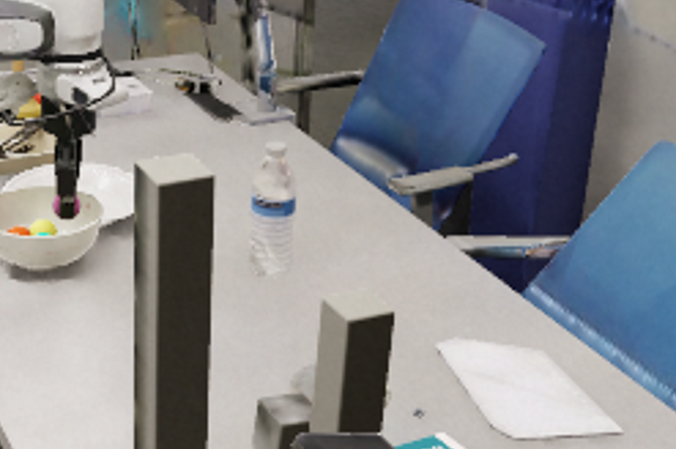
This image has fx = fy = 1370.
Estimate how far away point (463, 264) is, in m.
1.98
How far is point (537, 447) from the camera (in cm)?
155.7
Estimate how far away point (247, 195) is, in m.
2.17
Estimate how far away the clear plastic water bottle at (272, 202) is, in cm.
197.1
